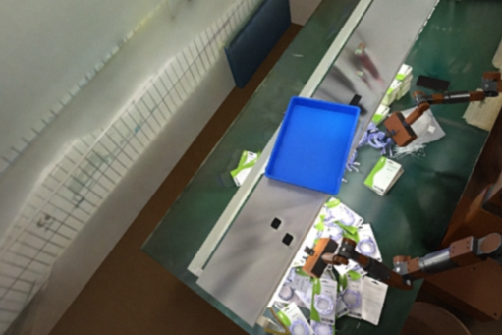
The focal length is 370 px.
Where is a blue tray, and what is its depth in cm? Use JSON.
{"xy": [316, 140], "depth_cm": 164.5}
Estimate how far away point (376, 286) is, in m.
1.67
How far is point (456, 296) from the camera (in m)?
1.97
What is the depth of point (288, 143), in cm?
167.7
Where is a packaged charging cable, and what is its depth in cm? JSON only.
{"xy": [355, 286], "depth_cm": 168.9}
